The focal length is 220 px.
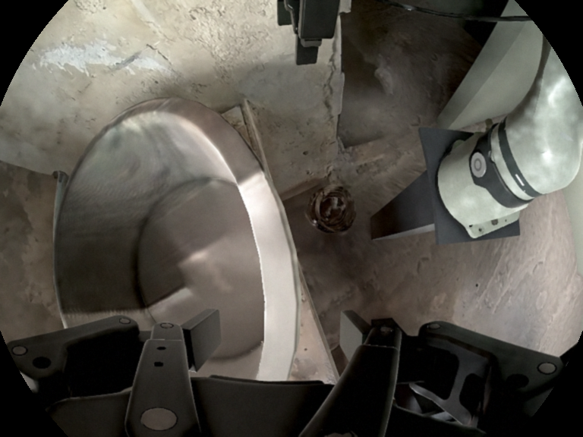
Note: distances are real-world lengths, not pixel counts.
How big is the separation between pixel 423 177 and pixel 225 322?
55.0 centimetres

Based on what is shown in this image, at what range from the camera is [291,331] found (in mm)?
138

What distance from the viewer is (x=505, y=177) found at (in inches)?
6.41

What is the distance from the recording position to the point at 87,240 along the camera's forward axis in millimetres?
291

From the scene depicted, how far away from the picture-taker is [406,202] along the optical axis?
0.60 m

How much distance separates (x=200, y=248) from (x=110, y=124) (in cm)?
27.7

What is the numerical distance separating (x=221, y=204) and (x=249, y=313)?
0.21 meters

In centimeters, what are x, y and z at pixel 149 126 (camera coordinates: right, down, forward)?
(-19.4, -12.7, 23.2)

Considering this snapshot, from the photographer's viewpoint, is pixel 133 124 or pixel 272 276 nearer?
pixel 272 276

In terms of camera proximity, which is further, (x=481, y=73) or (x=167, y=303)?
(x=481, y=73)

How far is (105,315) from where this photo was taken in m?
0.29

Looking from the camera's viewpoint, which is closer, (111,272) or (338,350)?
(111,272)

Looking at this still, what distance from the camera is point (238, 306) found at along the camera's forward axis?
358 millimetres

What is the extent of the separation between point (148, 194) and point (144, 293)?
0.23m

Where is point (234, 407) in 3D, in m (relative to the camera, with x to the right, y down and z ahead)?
(-0.011, 0.038, 0.030)

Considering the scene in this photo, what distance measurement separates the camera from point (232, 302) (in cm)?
36.1

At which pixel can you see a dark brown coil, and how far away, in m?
(329, 199), 1.139 m

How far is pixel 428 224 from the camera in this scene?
44.8 cm
